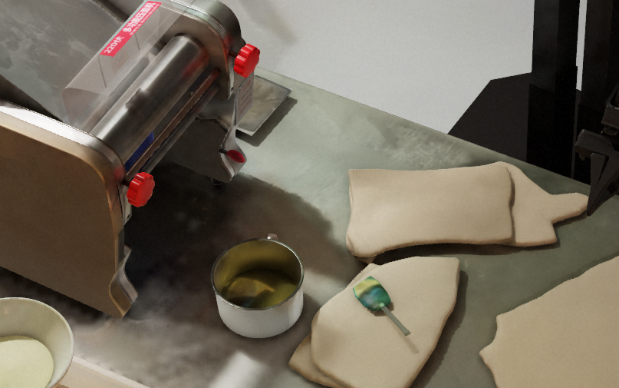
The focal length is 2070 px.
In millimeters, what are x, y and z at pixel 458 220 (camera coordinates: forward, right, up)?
(3068, 220, -39)

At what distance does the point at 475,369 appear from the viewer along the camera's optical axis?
2914 mm

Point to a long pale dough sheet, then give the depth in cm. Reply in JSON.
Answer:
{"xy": [561, 385], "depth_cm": 287.8}

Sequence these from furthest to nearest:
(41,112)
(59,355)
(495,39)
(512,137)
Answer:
1. (495,39)
2. (512,137)
3. (41,112)
4. (59,355)

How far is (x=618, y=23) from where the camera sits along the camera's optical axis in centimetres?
334.7

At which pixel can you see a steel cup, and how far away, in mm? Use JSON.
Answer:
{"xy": [263, 288], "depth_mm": 3016}

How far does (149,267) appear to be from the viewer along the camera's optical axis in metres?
3.07

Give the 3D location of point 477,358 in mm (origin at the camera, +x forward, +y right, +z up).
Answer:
(2927, 237, -232)

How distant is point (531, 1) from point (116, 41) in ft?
6.37

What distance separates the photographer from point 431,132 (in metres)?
3.22

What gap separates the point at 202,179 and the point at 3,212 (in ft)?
1.21

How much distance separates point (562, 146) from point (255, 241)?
33.40 inches

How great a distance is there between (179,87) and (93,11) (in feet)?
0.57

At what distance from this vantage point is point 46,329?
8.381ft

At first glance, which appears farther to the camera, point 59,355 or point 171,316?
point 171,316

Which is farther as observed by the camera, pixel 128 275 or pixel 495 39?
pixel 495 39

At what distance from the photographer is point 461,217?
307.1 cm

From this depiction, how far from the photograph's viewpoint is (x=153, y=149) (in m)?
2.85

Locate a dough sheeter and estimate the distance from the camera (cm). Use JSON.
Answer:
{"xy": [116, 57], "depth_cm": 272.9}

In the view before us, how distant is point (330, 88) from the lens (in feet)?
14.40
